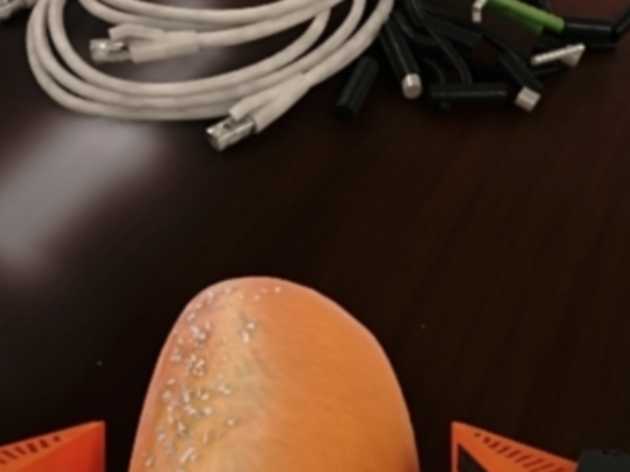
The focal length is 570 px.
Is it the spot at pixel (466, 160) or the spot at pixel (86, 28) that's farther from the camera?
spot at pixel (86, 28)

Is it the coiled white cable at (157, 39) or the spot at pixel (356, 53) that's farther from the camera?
spot at pixel (356, 53)

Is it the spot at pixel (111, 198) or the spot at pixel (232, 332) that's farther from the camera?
spot at pixel (111, 198)

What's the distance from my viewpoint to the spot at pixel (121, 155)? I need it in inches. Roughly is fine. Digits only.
10

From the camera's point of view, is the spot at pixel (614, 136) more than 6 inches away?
Yes

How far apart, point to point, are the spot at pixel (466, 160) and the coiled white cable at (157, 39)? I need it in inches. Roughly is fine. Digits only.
6

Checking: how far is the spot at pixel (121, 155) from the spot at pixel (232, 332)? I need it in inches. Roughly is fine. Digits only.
6

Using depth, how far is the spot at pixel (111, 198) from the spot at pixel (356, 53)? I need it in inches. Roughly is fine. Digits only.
6

